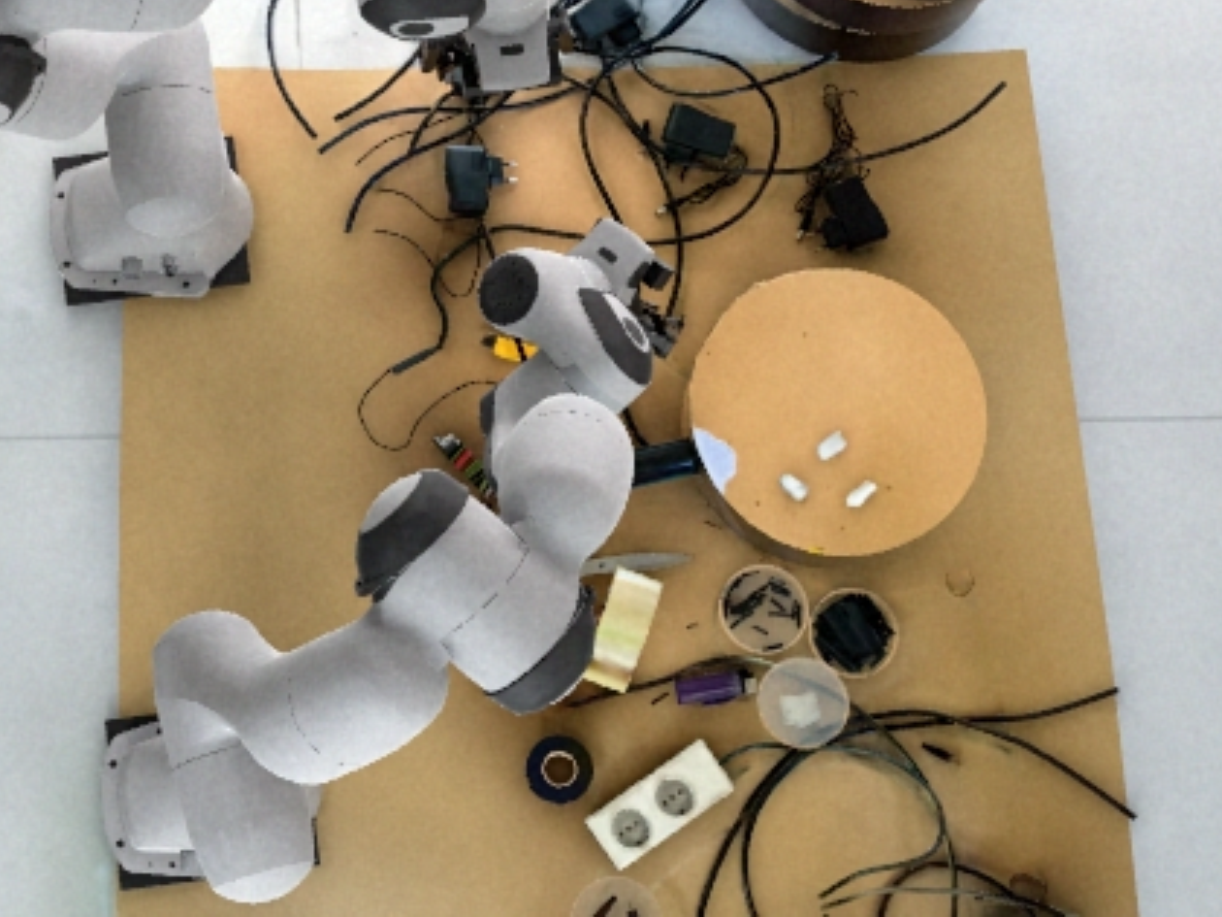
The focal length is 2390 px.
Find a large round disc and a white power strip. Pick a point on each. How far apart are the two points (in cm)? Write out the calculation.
Large round disc: pixel (827, 359), depth ≈ 248.4 cm
White power strip: pixel (635, 836), depth ≈ 239.2 cm
Difference in the image plane ≈ 51.8 cm
Depth difference = 248.4 - 239.2 = 9.2 cm
Straight-line distance = sqrt(difference in the image plane^2 + depth difference^2) = sqrt(51.8^2 + 9.2^2) = 52.6 cm
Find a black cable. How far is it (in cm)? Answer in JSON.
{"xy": [1008, 895], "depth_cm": 237.8}
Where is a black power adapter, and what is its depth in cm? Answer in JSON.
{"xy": [461, 161], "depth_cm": 261.7}
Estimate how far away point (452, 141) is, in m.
2.656
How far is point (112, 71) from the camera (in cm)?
219.8
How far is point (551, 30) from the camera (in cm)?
226.5
